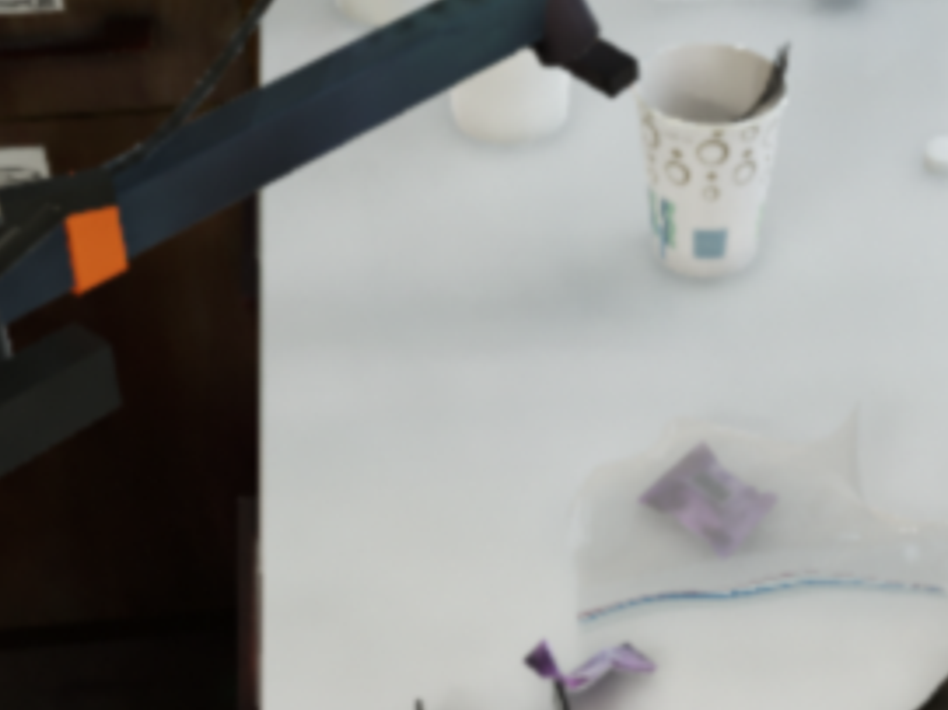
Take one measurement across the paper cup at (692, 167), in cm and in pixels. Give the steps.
True size ≈ 13.1 cm
Endpoints: (671, 268), (720, 42)
Apparent size = √((720 - 671)² + (268 - 42)²) = 231 px
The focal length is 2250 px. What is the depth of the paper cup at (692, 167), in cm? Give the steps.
Depth = focal length × true size / apparent size = 2250 × 13.1 / 231 = 127.6 cm
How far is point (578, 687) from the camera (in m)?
1.023
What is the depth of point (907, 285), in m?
1.304
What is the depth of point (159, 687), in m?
2.240
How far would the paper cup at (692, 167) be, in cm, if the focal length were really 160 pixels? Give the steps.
Depth = focal length × true size / apparent size = 160 × 13.1 / 231 = 9.1 cm
